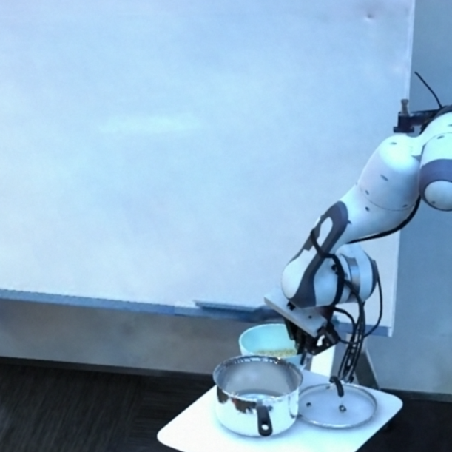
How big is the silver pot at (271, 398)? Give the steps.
True size: about 15.8 cm
Edge pixels: (216, 396), (297, 396)
Size in the image = 297 - 216 = 81 px
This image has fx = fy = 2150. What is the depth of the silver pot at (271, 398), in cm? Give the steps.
Distance from the camera = focal length * true size / size in the image = 2150 * 15.8 / 81 = 419.4 cm
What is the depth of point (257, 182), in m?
4.83
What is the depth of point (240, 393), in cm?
433.3
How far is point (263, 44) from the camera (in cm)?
467.5
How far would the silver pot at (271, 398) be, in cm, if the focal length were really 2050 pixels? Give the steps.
Distance from the camera = focal length * true size / size in the image = 2050 * 15.8 / 81 = 399.9 cm
